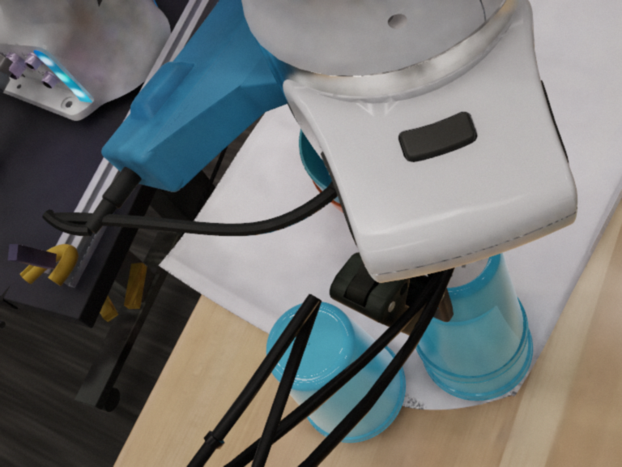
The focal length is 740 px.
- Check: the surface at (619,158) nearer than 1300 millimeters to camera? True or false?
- true
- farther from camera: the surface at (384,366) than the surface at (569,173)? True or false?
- true
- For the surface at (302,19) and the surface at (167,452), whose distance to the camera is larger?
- The surface at (167,452) is deeper.
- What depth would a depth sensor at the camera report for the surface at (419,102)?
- Roughly 214 millimeters from the viewpoint.
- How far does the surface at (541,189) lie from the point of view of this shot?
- Roughly 203 millimeters.
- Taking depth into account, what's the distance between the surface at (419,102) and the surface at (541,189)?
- I'd say 42 millimeters.
